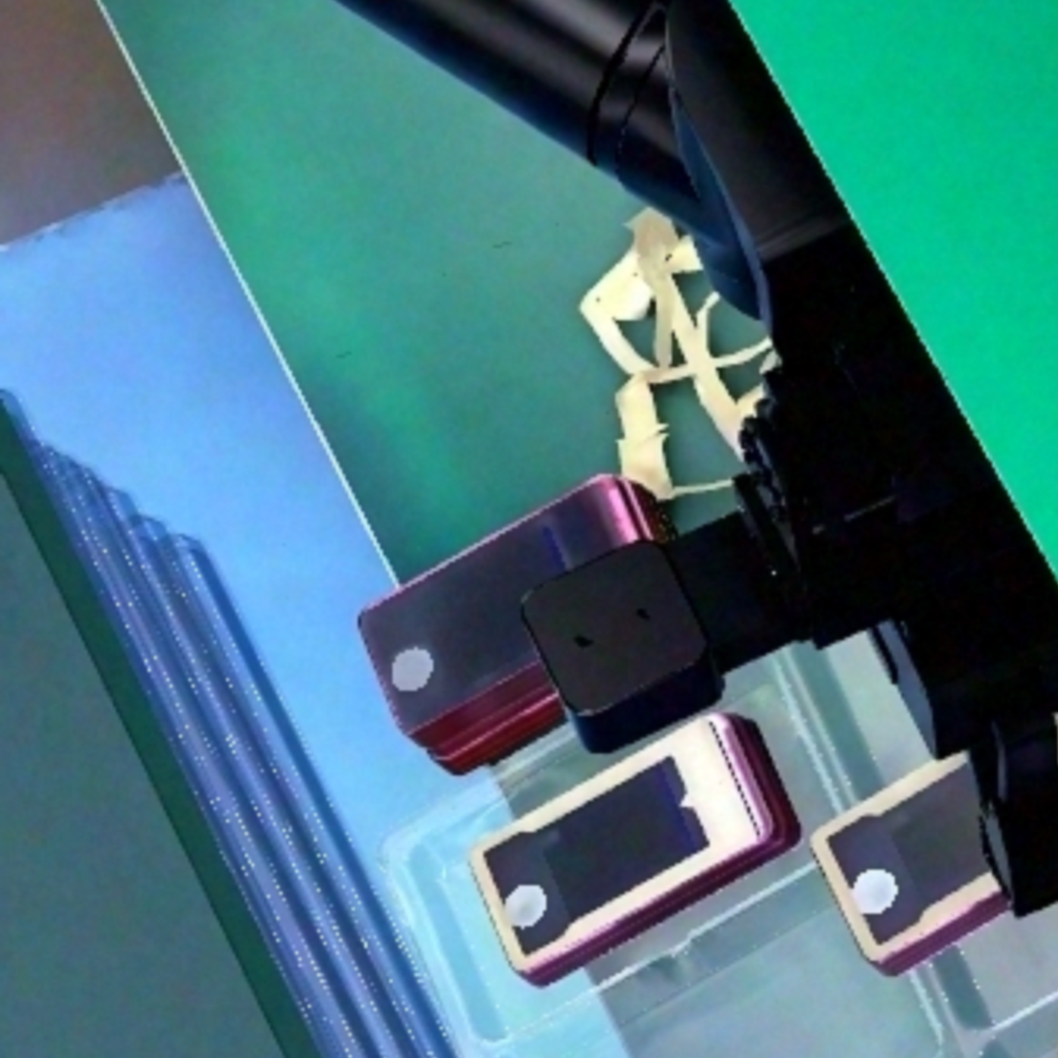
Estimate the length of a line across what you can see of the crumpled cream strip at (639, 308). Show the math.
True size ~ 4.6 cm
Opposite edges: (612, 356), (678, 240)
Size in the image = sqrt((678 - 612)**2 + (356 - 240)**2) = 133 px
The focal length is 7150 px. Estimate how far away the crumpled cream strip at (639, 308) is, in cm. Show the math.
Distance from the camera = focal length * true size / size in the image = 7150 * 4.6 / 133 = 247.3 cm
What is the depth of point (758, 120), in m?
1.996
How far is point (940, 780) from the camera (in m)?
2.278
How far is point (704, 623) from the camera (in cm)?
207.1
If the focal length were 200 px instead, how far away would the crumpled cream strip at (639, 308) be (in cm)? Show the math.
Distance from the camera = focal length * true size / size in the image = 200 * 4.6 / 133 = 6.9 cm
